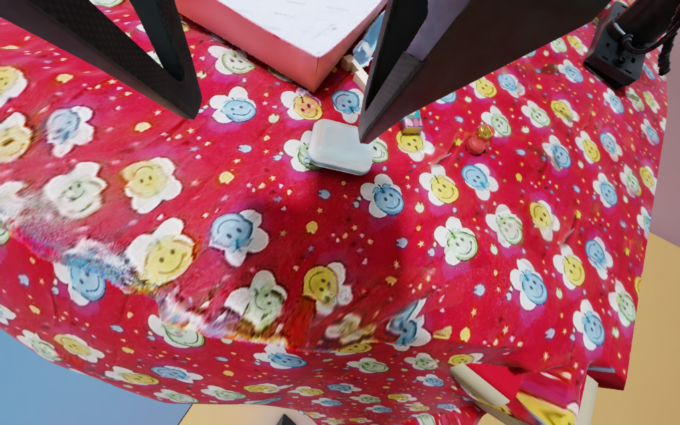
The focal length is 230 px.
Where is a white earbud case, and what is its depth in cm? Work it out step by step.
Pixel: (343, 151)
Endpoints: (310, 140), (372, 153)
Size in the image = sqrt((372 - 310)**2 + (153 - 140)**2) = 63 px
Real size ~ 5.3 cm
Distance from the camera = focal length * real size / size in the image = 230 * 5.3 / 63 = 19.3 cm
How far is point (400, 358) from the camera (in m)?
0.21
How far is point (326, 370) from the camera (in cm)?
22.5
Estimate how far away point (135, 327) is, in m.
0.17
